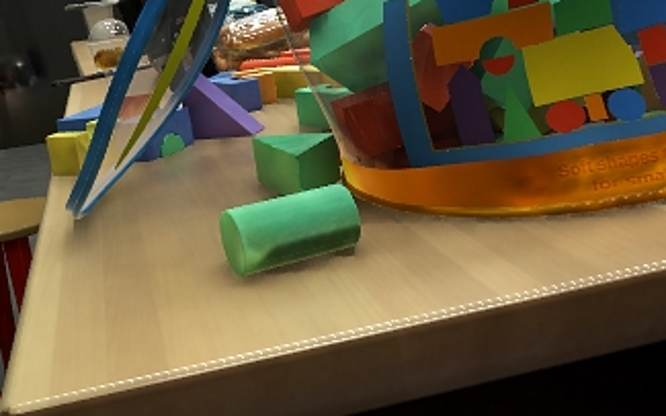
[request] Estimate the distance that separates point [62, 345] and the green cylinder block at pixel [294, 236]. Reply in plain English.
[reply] Roughly 136 millimeters in a straight line.
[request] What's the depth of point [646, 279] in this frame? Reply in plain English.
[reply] The camera is 449 millimeters from point [646, 279].
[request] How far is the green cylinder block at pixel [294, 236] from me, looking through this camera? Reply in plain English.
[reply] 507 millimeters.
